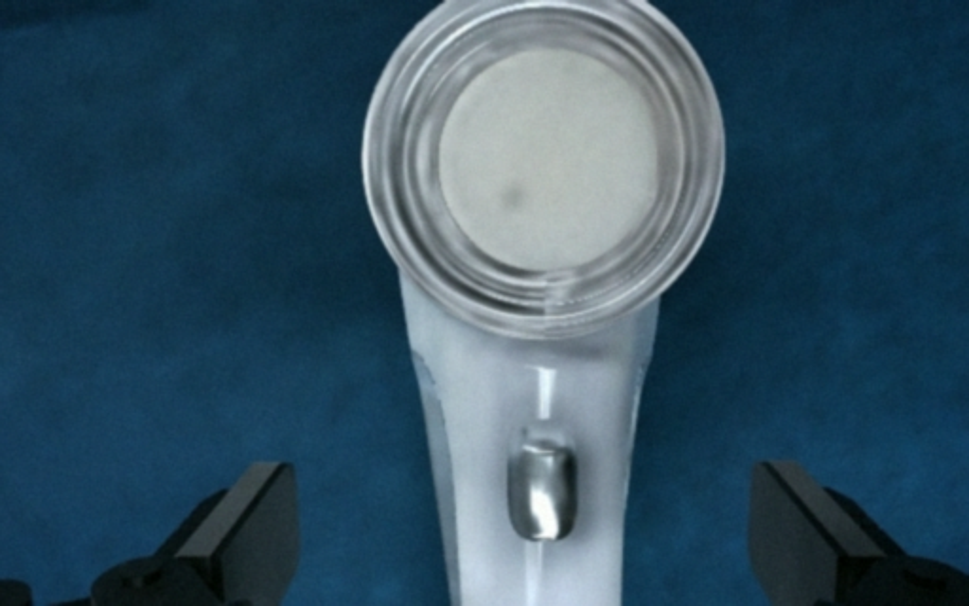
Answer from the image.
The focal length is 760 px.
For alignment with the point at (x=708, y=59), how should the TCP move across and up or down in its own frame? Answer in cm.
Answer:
Right: 5.0 centimetres, up: 9.1 centimetres
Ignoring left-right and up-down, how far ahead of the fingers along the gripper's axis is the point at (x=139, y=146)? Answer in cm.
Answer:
7.2 centimetres
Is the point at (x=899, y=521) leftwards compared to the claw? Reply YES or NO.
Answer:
NO
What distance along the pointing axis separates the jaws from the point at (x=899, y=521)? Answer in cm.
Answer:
7.4 centimetres
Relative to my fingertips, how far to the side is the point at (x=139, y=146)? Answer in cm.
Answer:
Left: 10.5 centimetres
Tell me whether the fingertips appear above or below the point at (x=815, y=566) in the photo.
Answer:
Above
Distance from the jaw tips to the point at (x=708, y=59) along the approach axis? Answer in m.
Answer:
0.074 metres
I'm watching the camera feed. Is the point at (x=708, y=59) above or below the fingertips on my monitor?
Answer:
Above
